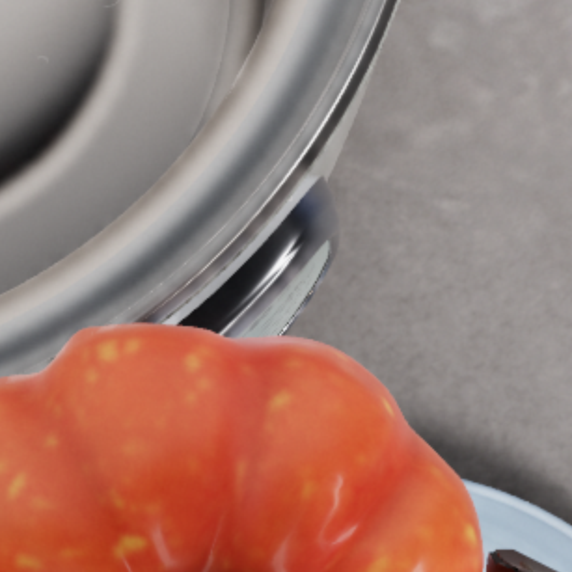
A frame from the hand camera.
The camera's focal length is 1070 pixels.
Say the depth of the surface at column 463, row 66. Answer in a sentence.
It's 32.3cm away.

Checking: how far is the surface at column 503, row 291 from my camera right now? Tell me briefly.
Around 31.6cm.

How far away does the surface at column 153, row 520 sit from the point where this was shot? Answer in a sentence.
The surface at column 153, row 520 sits about 10.4cm away.

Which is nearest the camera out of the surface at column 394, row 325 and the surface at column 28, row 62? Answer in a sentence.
The surface at column 28, row 62 is closest.

